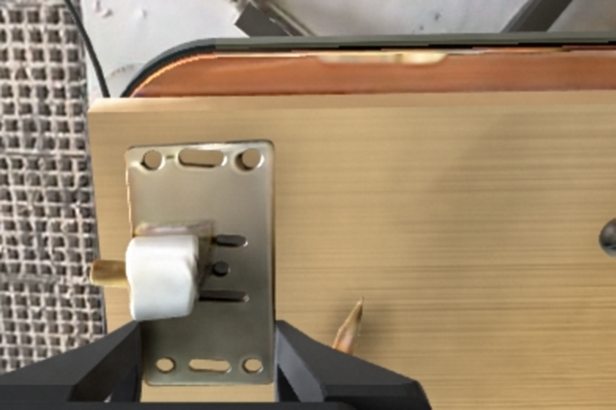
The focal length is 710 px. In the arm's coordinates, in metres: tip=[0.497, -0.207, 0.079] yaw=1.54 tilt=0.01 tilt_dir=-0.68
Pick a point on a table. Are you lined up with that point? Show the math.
Table: pixel (604, 63)
Spot straight below the gripper: (211, 276)
Offset right in the image ≈ 0.126 m
Offset up in the image ≈ 0.068 m
Image right, in the arm's axes = (cos(yaw), sin(yaw)) = (cos(1.54), sin(1.54)) = (0.031, 1.000)
Image up, in the arm's axes = (-sin(yaw), cos(yaw)) = (-1.000, 0.031)
Move = offset right × image right + offset up × image up = 0.126 × (0.031, 1.000) + 0.068 × (-1.000, 0.031) = (-0.064, 0.128) m
Target = tip + move = (0.497, -0.207) + (-0.064, 0.128) = (0.433, -0.079) m
Length of the move = √((-0.064)² + 0.128²) = 0.143 m
Lined up (within 0.02 m)? 0.143 ≥ 0.02, so no
